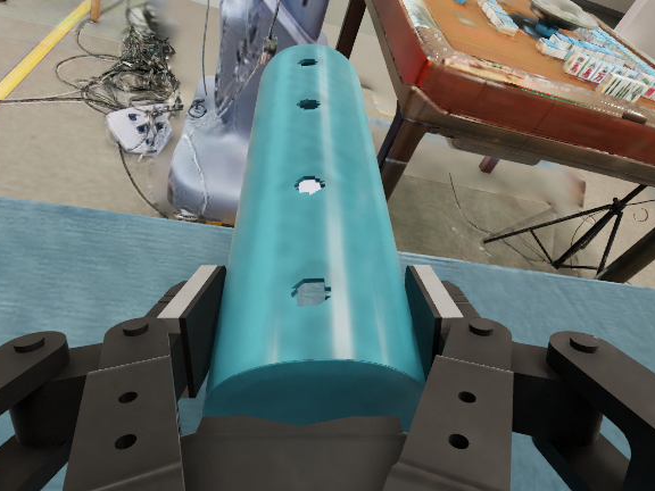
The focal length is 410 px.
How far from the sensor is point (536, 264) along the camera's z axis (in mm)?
1736

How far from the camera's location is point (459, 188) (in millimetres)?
1964

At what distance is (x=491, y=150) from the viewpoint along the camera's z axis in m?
1.29

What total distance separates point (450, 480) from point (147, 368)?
0.155ft

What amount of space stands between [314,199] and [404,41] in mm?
914

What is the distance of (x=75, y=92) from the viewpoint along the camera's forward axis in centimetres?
162.6

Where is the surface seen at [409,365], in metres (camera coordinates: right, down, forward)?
(0.018, 0.026, 0.090)

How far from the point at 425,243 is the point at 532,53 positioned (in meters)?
0.79

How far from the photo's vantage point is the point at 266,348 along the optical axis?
0.09 metres

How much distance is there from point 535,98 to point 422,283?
2.840ft

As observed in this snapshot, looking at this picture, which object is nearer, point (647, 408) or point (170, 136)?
point (647, 408)

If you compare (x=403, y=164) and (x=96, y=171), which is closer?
(x=403, y=164)

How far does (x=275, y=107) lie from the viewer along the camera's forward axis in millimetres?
161

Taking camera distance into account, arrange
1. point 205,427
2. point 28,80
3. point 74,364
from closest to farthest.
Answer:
point 205,427, point 74,364, point 28,80

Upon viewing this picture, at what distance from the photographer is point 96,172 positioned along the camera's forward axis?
1.39m

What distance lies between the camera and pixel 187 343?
96 mm

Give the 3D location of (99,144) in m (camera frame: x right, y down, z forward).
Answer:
(-0.815, -0.360, 1.476)
